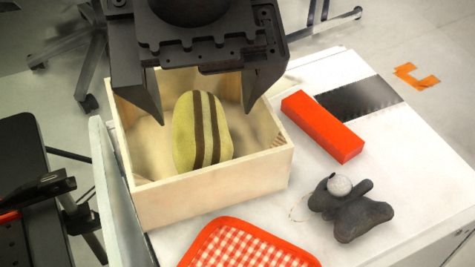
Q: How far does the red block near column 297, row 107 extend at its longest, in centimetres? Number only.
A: 9.3
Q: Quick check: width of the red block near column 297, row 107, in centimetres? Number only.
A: 3.1
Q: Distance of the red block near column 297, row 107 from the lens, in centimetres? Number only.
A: 42.9
